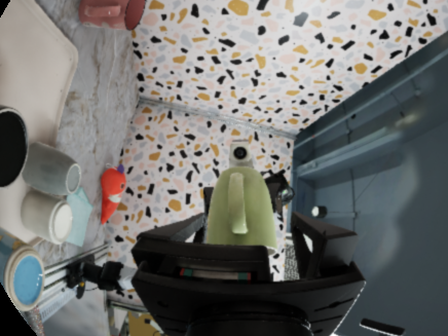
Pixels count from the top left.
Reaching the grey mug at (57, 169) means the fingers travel 288 millimeters to the left, 26 millimeters up and 34 millimeters forward.
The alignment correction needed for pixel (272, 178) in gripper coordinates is 50 millimeters to the right and 52 millimeters down.
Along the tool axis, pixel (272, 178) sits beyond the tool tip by 231 millimeters.
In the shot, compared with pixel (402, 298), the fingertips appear higher.
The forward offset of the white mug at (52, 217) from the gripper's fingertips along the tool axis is 8 millimeters.
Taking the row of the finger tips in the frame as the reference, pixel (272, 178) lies above it.
